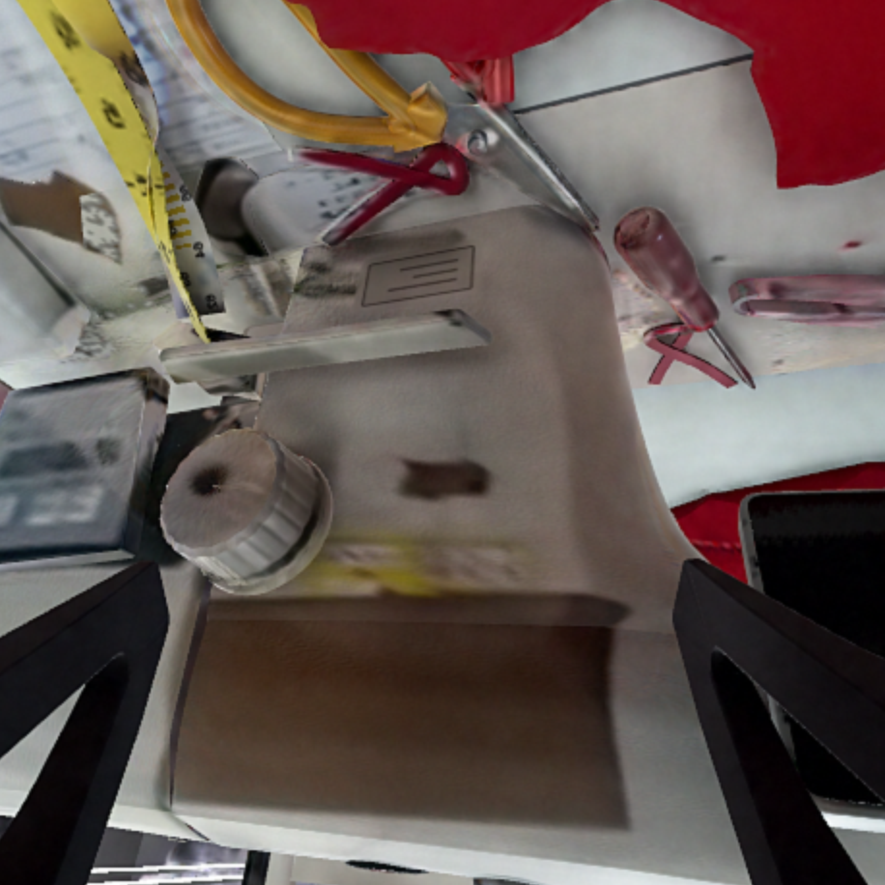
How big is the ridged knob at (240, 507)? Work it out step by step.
Real span ~ 4.0 cm
Edge pixels: (197, 566), (285, 448)
Apparent span = sqrt((285 - 197)**2 + (566 - 448)**2) = 147 px
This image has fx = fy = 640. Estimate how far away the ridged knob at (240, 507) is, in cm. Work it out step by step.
Distance from the camera = focal length * real span / apparent span = 640 * 4.0 / 147 = 17.4 cm
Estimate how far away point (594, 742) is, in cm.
14.6
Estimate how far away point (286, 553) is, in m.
0.18
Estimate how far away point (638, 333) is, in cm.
31.1
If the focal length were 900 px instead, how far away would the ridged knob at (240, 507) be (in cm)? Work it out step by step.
Distance from the camera = focal length * real span / apparent span = 900 * 4.0 / 147 = 24.5 cm
